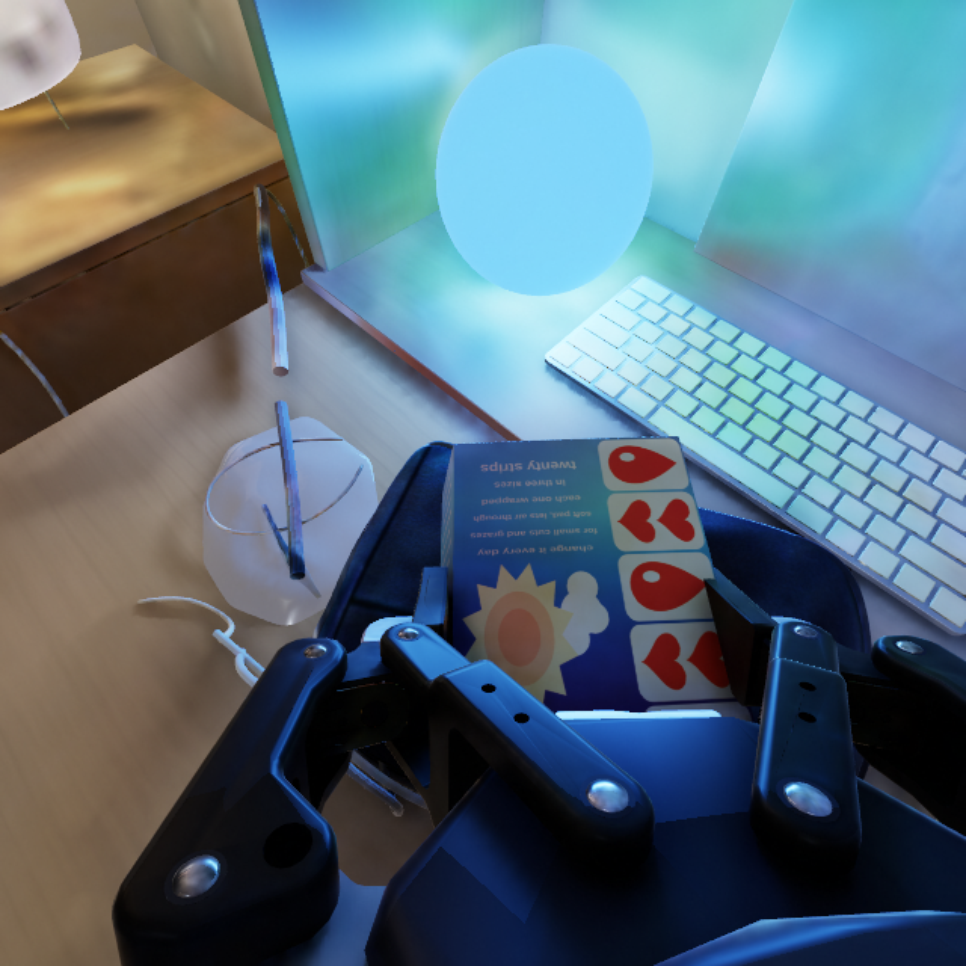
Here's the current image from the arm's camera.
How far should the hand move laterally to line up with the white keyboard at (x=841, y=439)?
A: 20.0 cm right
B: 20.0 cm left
A
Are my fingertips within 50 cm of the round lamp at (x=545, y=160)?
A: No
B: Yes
B
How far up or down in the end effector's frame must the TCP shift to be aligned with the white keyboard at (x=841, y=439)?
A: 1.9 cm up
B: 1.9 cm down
A
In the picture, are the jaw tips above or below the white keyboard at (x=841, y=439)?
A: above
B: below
B
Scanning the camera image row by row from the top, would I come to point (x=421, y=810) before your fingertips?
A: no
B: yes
A
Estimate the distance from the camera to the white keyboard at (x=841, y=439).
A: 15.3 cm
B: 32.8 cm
B
